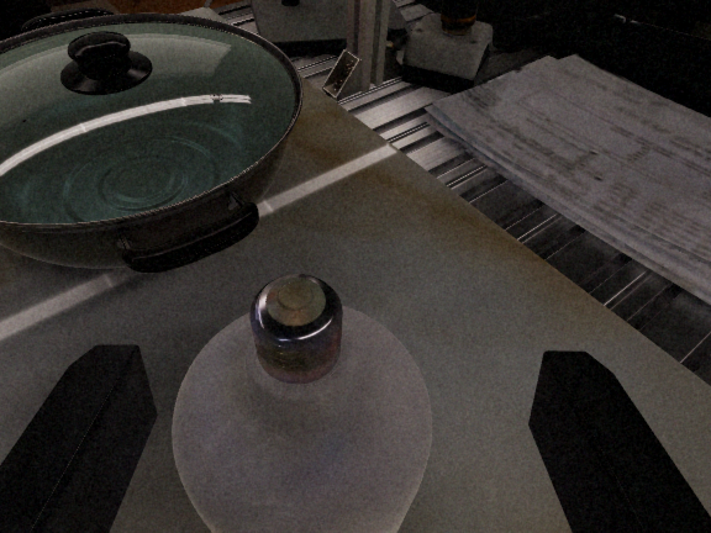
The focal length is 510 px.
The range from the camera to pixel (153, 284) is 35.7 cm.
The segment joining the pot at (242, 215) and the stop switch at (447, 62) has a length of 33.4 cm.
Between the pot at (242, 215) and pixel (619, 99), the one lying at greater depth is pixel (619, 99).
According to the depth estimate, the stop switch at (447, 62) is 52.3 cm from the camera.
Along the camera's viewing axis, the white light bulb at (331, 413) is 15.7 cm out.
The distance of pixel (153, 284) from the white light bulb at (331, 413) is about 24.5 cm.
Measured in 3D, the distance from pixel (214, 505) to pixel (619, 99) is 54.9 cm.
